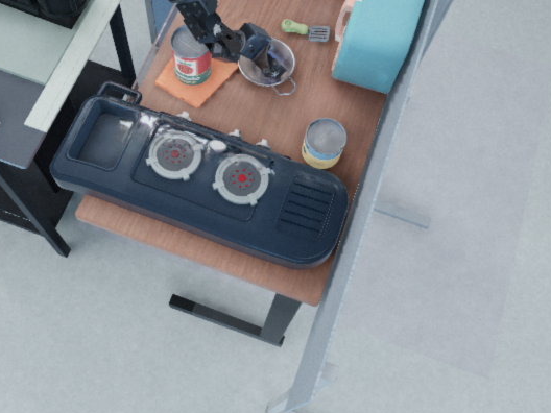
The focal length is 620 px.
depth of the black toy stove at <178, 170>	1.0 m
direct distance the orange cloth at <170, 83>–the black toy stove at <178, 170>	0.2 m
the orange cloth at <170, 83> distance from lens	1.0 m
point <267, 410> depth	1.5 m
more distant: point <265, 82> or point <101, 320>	point <101, 320>
